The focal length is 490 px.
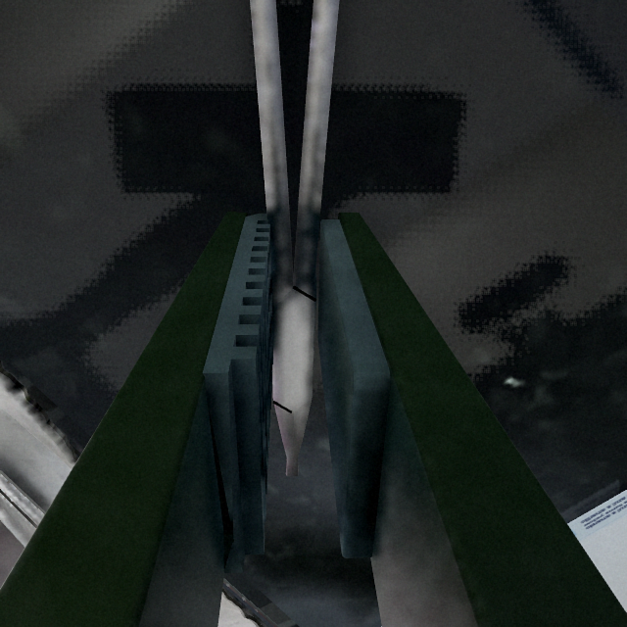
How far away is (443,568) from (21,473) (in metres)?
0.178

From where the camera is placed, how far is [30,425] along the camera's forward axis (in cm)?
12.9

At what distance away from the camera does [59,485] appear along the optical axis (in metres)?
0.167

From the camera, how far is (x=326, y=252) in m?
0.067

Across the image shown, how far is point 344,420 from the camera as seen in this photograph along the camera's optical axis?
0.153ft

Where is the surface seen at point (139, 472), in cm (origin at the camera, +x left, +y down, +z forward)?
(1.0, 0.9, 2.9)

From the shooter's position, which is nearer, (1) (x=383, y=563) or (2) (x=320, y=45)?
(1) (x=383, y=563)

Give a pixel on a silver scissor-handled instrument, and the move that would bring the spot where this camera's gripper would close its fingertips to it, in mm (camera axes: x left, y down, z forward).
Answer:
[293, 375], offset (0, 17, 2)

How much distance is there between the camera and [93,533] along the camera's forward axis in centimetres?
2.5

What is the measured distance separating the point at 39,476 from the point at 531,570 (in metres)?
0.180

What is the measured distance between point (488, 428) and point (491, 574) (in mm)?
11

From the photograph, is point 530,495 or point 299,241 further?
point 299,241

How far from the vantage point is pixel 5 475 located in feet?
0.519

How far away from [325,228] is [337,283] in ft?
0.069

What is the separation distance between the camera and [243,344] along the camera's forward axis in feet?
0.144

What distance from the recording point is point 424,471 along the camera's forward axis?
30mm

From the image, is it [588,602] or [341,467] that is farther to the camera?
[341,467]

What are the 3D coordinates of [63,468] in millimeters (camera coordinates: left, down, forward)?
(84, 52, 164)
